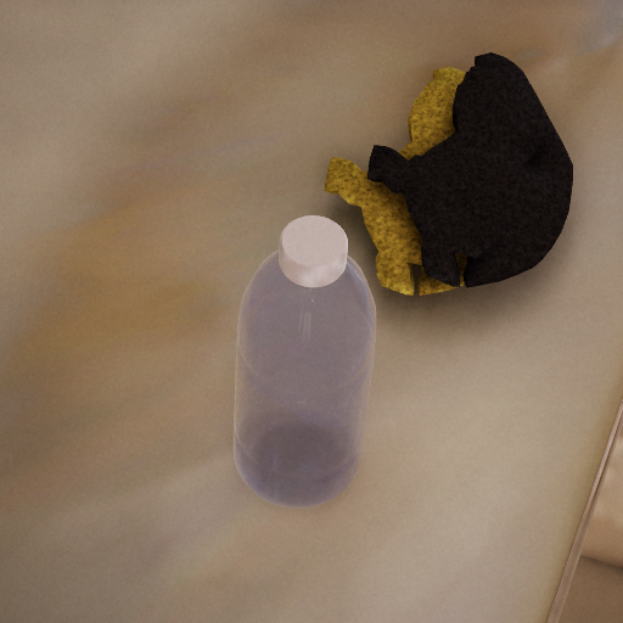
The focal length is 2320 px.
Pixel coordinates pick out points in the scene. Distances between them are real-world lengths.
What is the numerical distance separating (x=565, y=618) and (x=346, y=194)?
1.334ft

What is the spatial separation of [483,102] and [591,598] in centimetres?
41.3

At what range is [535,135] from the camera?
1243 millimetres

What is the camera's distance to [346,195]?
1.227 m

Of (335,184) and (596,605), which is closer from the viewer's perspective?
(335,184)

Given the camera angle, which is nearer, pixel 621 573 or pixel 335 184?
pixel 335 184

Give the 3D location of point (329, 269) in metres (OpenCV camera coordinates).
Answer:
(0.008, -0.018, 1.004)

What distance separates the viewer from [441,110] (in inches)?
49.28

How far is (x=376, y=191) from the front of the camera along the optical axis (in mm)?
1227

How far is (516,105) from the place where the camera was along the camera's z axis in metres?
1.248

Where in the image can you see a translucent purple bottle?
(319, 425)

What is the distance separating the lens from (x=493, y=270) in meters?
1.197

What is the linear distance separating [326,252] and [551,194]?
0.830 feet

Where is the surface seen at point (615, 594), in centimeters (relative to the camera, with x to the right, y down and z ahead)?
(19.8, 18.5, 151.4)

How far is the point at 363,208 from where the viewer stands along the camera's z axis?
122.2cm

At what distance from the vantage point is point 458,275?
1.194 m

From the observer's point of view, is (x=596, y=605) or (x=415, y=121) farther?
(x=596, y=605)

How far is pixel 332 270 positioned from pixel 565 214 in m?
0.251
